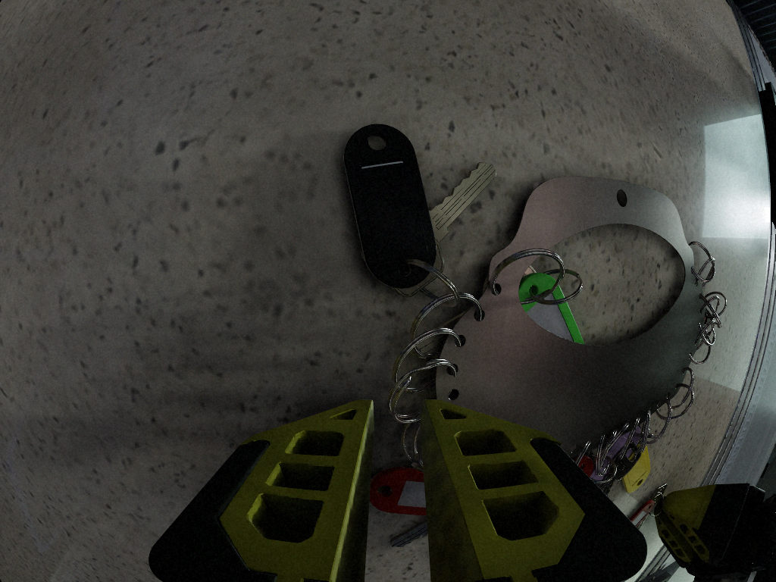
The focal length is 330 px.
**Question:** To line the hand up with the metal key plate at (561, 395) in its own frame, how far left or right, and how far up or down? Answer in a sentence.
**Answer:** Shift 6.5 cm right and 1.3 cm down.

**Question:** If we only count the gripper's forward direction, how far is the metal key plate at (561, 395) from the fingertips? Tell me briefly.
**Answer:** About 1.6 cm.

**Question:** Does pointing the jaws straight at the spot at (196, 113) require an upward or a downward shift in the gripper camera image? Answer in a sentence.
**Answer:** Move up in the image.

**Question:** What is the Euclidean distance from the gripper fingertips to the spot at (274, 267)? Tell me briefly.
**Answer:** Something like 5.5 cm.

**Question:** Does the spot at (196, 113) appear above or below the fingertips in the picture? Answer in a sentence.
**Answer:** In the picture, the spot at (196, 113) is above the fingertips.

